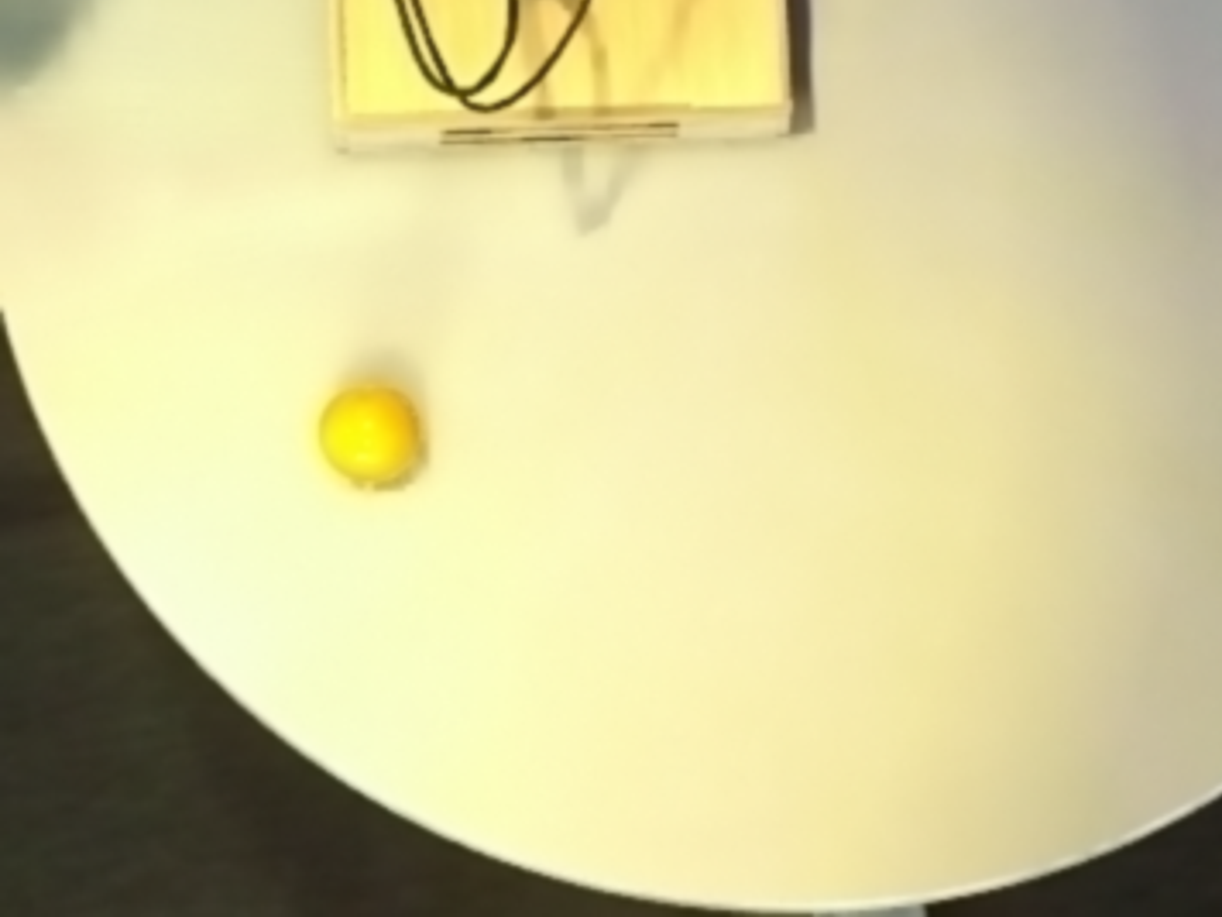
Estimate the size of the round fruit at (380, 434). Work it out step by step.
Physical size ≈ 6.1 cm
Opposite edges: (320, 434), (422, 434)
Size in pixels = 422 − 320 = 102 px
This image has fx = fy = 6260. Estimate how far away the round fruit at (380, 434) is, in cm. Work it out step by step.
Depth = focal length × physical size ÷ size in pixels = 6260 × 6.1 ÷ 102 = 374.4 cm
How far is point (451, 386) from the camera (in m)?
3.829
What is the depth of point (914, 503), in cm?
382.4
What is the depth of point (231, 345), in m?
3.828
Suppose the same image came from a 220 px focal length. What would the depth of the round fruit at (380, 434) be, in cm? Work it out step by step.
Depth = focal length × physical size ÷ size in pixels = 220 × 6.1 ÷ 102 = 13.2 cm
